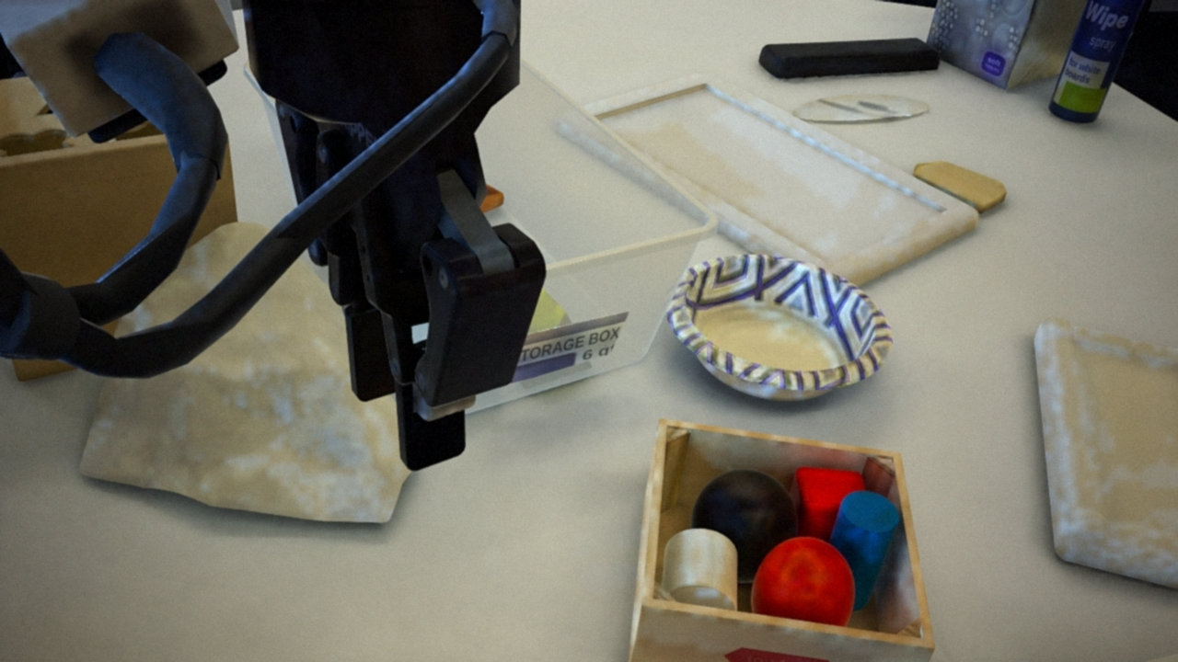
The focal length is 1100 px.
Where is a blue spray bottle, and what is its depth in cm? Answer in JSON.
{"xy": [1082, 85], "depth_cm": 110.1}
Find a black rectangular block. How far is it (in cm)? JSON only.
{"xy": [888, 51], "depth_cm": 118.5}
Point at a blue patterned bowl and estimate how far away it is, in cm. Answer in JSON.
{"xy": [806, 350], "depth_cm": 76.3}
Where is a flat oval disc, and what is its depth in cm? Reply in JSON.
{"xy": [836, 105], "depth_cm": 110.3}
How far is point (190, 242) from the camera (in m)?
0.669
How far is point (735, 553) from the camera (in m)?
0.544
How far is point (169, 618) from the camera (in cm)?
53.8
